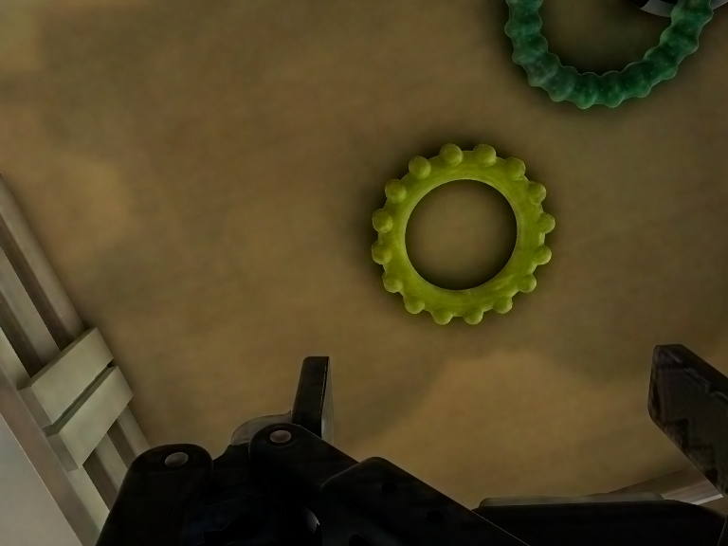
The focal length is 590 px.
[request] Is the green ring at [624, 83] to your left, gripper-wise? (Y/N)
[reply] N
[request] What's the along-axis gap between the gripper tips and the green ring at [624, 83]?
[reply] 4.8 centimetres
[request] how far left right up down to get on point [347, 77]
[reply] left 3.9 centimetres / up 8.1 centimetres
[request] Sideways move to line up with the lime green ring at [442, 308], please.
[reply] left 0.4 centimetres
[request] how much do we translate the arm in the plane at right angles to the fingers to target point [599, 165]
[reply] right 5.3 centimetres / up 5.0 centimetres
[request] If the hand keeps moving straight where it points, how far until the fingertips are level with the lime green ring at [442, 308]?
[reply] 5.1 centimetres
